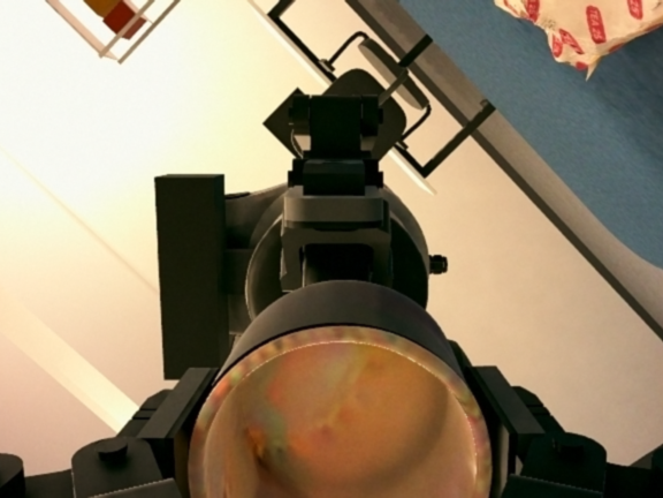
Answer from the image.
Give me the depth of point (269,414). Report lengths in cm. About 15.8 cm
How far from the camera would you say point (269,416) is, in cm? About 15.8 cm
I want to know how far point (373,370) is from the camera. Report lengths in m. About 0.155 m
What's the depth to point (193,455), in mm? About 121 mm
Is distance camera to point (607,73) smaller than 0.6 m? Yes
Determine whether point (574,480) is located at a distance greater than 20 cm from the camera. No
